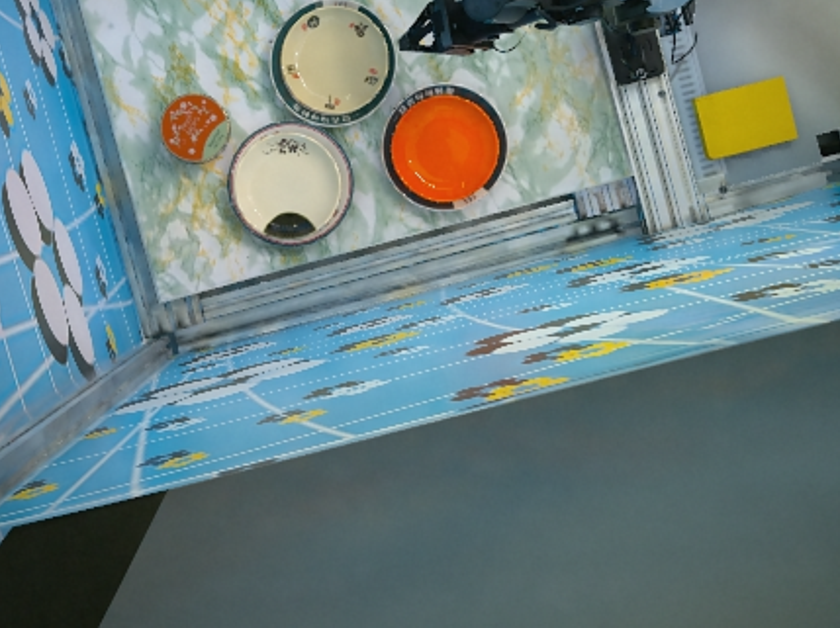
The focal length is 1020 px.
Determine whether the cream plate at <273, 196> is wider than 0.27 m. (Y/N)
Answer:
N
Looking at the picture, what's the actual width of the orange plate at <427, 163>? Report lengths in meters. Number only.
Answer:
0.15
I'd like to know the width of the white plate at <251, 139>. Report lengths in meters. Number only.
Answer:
0.18
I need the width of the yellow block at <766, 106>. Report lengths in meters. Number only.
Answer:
0.09
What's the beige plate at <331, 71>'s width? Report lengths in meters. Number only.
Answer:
0.15
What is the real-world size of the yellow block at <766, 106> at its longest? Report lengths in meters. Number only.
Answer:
0.13
